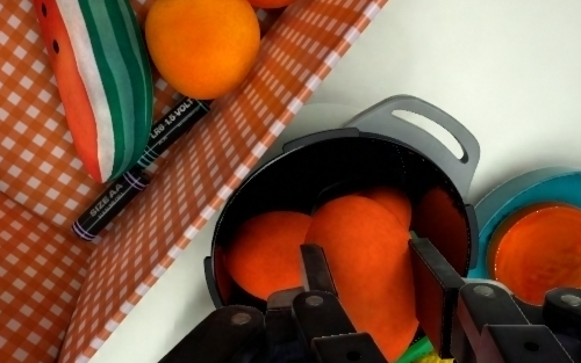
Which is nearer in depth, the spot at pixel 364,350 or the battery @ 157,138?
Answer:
The closer one is the spot at pixel 364,350.
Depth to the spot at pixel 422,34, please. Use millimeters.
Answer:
Somewhere near 283 millimeters.
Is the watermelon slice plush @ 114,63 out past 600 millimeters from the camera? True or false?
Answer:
False
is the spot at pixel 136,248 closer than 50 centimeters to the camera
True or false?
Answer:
True
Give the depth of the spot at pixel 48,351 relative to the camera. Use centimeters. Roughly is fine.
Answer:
22 centimeters or so.
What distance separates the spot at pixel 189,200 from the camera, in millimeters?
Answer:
Somewhere near 212 millimeters.
